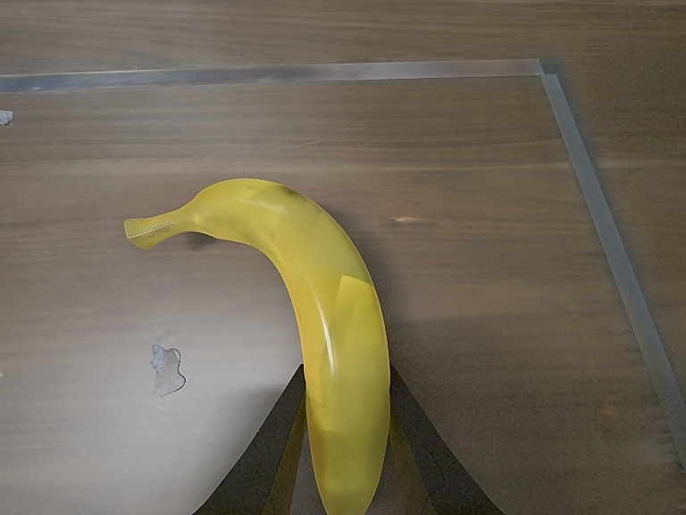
What's the camera's distance to the spot at x=186, y=379, in cm? Just the number.
Answer:
14.2
What's the additional depth of the spot at x=247, y=291 compared with the yellow banana at x=263, y=215, in cm? Just the number.
Answer:
4.3
Which has more distance from the camera: the spot at x=350, y=333 or the spot at x=237, y=256?
Answer:
spot at x=237, y=256
From this vantage point, how far off is the spot at x=176, y=333, in cm? Just the number.
Answer:
14.9
Find the distance between the spot at x=581, y=31 and the camera. Answer in cm. Just the number.
Answer:
22.5
